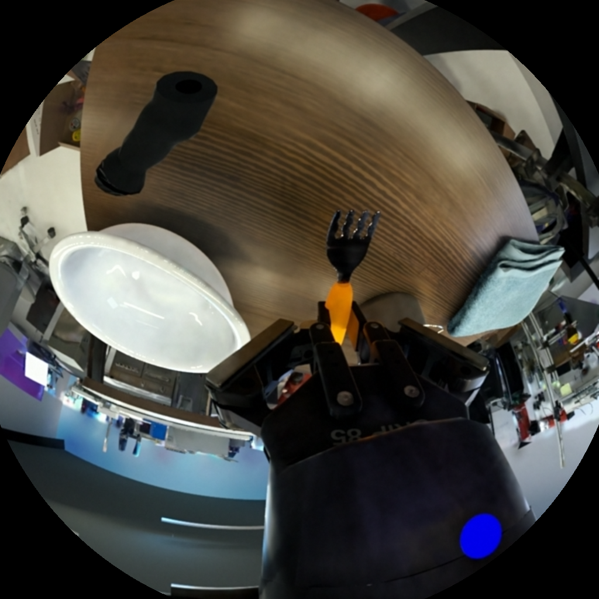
Along the camera's viewing axis, the orange handled fork near (354, 248) is 12.2 cm out.
Seen from the camera, the white basin near (140, 302) lies at a depth of 22.9 cm.
Looking through the camera, the light blue towel near (515, 288) is about 17.8 cm away.
The orange handled fork near (354, 248) and the white basin near (140, 302) sit about 25.4 cm from each other.
